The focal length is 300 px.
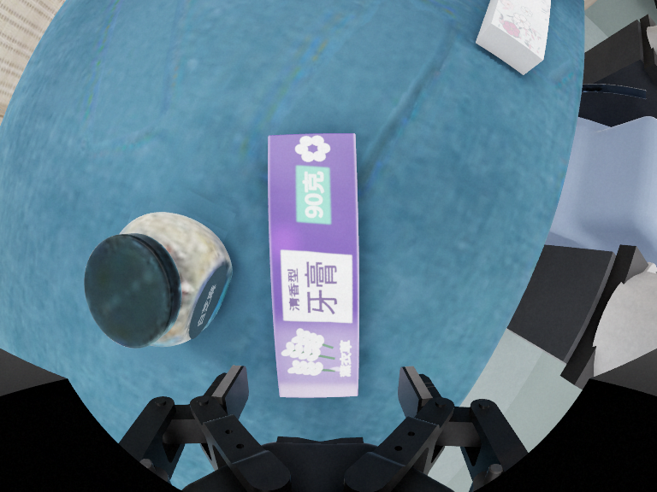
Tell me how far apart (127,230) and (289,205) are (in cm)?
10.9

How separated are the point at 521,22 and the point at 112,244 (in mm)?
368

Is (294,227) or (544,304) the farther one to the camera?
(544,304)

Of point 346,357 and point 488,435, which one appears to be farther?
point 346,357

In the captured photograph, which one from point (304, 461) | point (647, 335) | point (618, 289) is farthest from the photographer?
point (618, 289)

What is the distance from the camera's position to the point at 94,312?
0.449ft

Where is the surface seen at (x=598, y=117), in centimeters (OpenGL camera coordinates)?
(57.9, 27.6, -40.0)

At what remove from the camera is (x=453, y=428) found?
0.098 m

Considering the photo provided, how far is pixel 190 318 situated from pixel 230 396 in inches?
2.73

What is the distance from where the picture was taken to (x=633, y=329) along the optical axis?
0.551ft

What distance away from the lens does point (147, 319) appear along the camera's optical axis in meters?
0.138

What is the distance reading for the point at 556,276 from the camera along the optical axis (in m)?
0.312

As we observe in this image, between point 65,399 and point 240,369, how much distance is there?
0.148 metres

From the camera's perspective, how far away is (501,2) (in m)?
0.175

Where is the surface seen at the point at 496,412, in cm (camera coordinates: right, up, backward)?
(6.8, -6.8, -9.2)

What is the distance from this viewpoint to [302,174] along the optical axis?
187 millimetres

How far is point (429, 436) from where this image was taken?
80 millimetres

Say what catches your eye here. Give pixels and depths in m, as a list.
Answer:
- white box [514,35]: 0.177 m
- purple box [296,184]: 0.187 m
